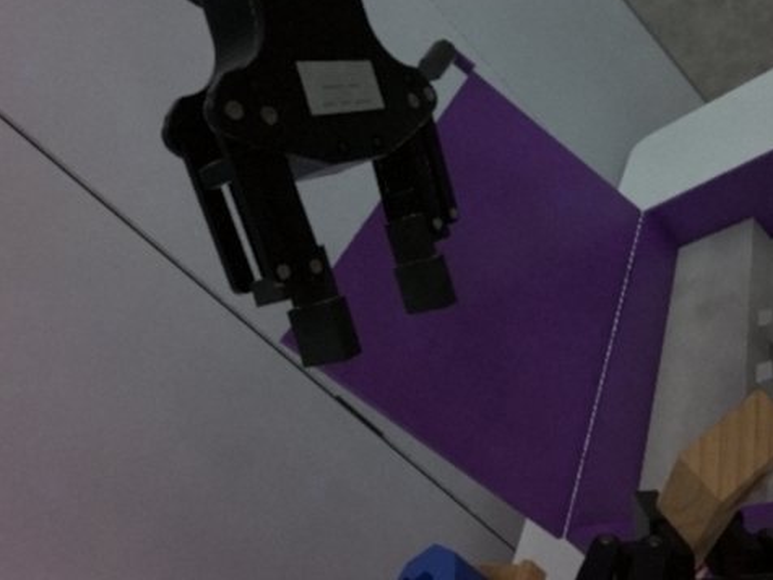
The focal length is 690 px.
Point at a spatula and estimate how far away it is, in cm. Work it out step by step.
Location: (746, 441)
Opposite edges: (678, 532), (771, 399)
Size in pixels = sqrt((771 - 678)^2 + (532 - 399)^2) = 162 px
Actual size ≈ 3.4 cm
Distance = focal length * actual size / size in pixels = 690 * 3.4 / 162 = 14.5 cm
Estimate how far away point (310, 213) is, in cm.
51.1
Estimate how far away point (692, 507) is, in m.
0.14
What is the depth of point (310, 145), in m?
0.18
